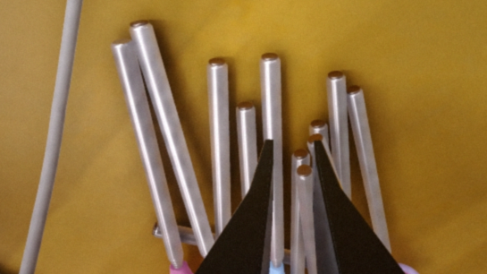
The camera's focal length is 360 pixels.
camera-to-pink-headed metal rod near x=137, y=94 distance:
157 mm
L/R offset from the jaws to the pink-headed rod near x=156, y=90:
Left 58 mm
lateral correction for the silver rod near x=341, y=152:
Right
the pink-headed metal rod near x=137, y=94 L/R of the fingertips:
Left
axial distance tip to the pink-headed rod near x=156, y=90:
24 mm
